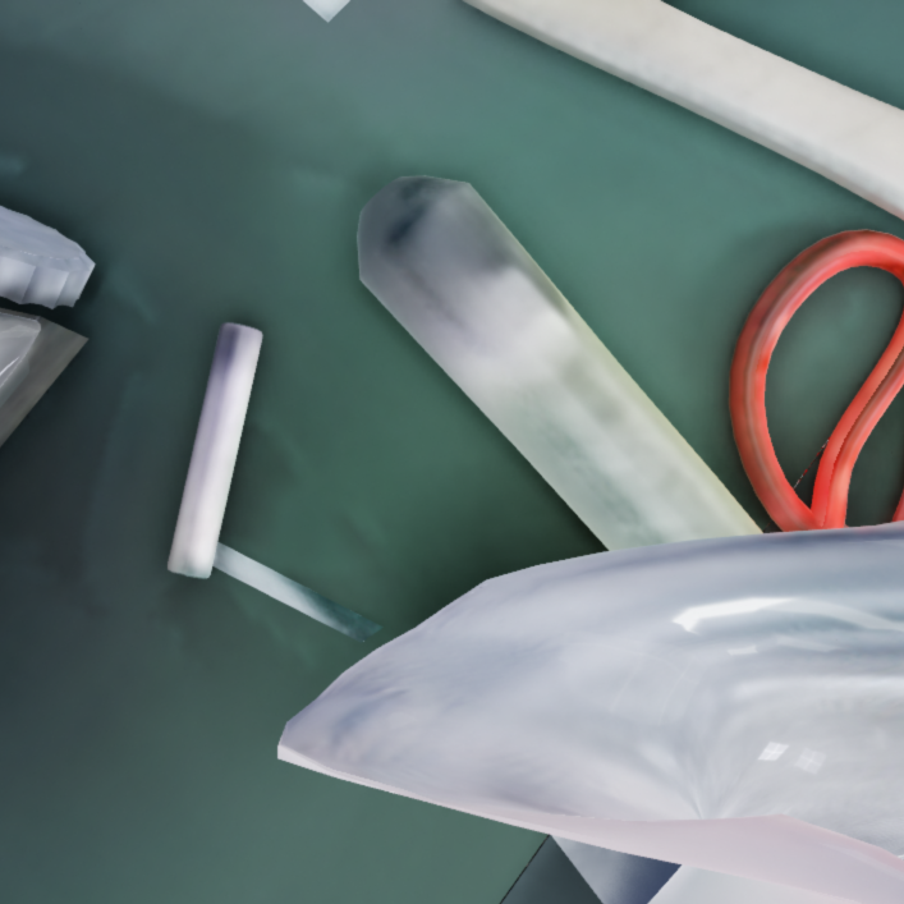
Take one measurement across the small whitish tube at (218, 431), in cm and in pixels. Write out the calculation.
True size ≈ 8.1 cm
Edge pixels: (187, 576), (242, 325)
Size in pixels = √((242 - 187)² + (576 - 325)²) = 257 px
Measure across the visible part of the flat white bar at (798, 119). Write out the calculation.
True size ≈ 2.6 cm
Edge pixels: (782, 154), (819, 75)
Size in pixels = √((819 - 782)² + (154 - 75)²) = 87 px
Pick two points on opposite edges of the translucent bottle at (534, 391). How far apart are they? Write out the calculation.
True size ≈ 4.1 cm
Edge pixels: (495, 425), (598, 338)
Size in pixels = √((598 - 495)² + (425 - 338)²) = 135 px
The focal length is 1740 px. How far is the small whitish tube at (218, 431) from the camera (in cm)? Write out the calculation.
Distance from the camera = focal length · true size / size in pixels = 1740 · 8.1 / 257 = 54.8 cm
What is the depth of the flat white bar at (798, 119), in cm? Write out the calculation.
Distance from the camera = focal length · true size / size in pixels = 1740 · 2.6 / 87 = 52.0 cm
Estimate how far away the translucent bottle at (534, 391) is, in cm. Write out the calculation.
Distance from the camera = focal length · true size / size in pixels = 1740 · 4.1 / 135 = 52.8 cm
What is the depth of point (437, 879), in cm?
55.1
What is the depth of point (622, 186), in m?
0.556
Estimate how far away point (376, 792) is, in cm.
55.4
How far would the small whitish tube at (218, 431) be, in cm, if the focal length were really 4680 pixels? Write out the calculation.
Distance from the camera = focal length · true size / size in pixels = 4680 · 8.1 / 257 = 147.5 cm
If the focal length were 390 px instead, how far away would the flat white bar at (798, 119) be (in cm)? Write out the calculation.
Distance from the camera = focal length · true size / size in pixels = 390 · 2.6 / 87 = 11.7 cm
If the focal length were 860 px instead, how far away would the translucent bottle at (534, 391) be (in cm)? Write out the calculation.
Distance from the camera = focal length · true size / size in pixels = 860 · 4.1 / 135 = 26.1 cm
